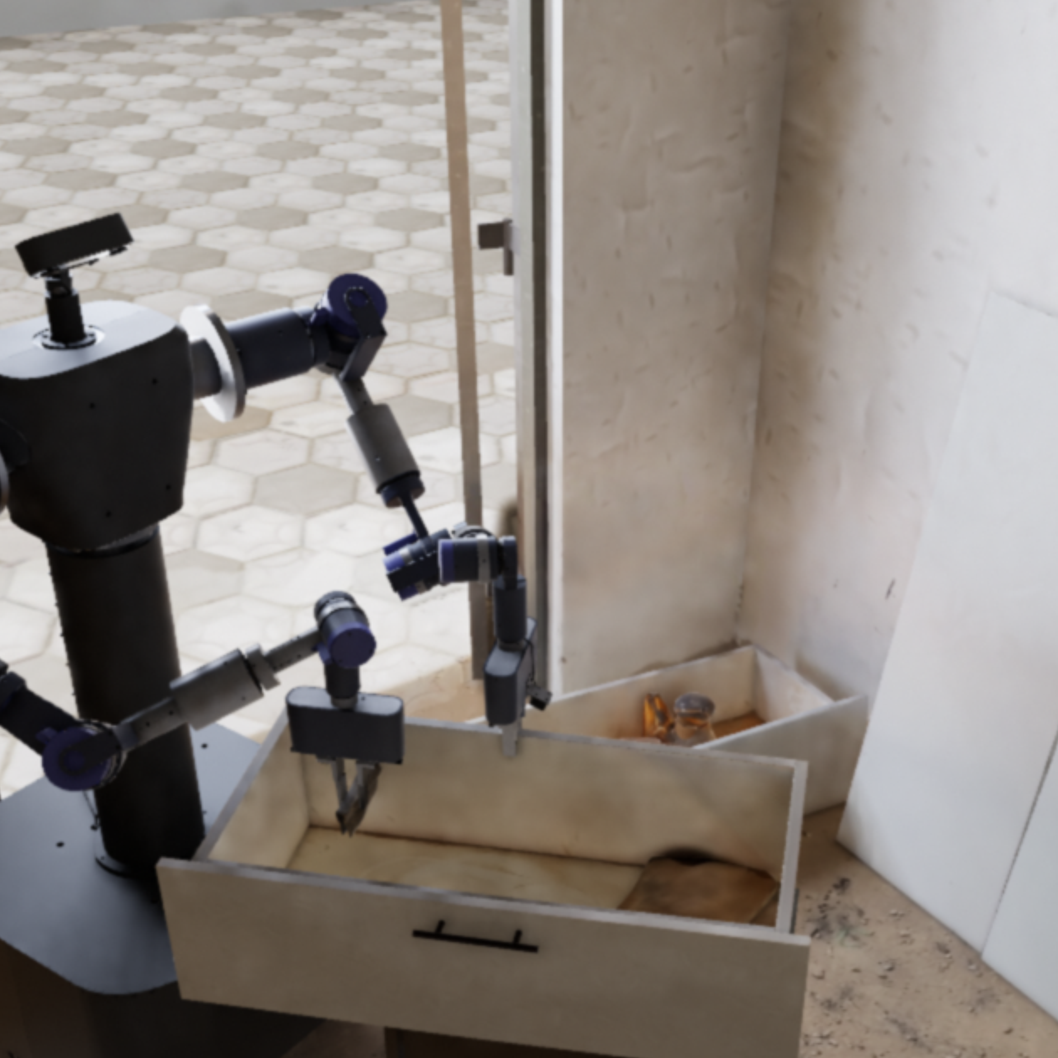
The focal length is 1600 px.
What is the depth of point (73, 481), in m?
2.14
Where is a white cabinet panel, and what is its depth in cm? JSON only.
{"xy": [991, 568], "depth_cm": 295.1}
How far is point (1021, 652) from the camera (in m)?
2.92
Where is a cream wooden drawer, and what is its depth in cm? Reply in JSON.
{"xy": [387, 922], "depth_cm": 203.9}
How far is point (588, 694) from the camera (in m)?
3.45
